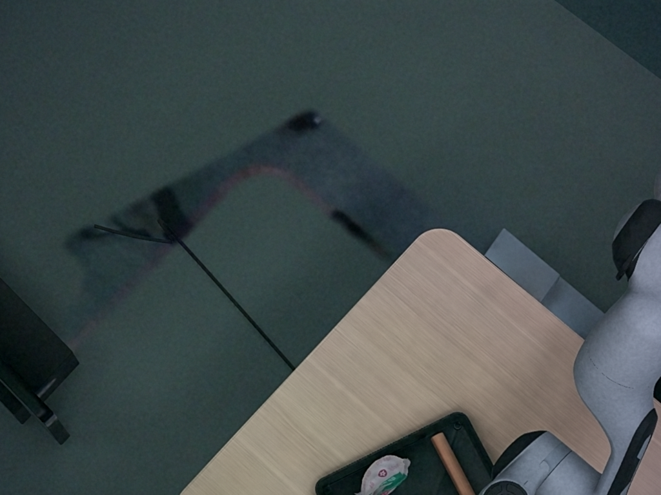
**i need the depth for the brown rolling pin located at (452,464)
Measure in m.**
3.24 m.

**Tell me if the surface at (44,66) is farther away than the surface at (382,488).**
Yep.

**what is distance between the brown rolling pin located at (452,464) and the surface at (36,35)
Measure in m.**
1.61 m.

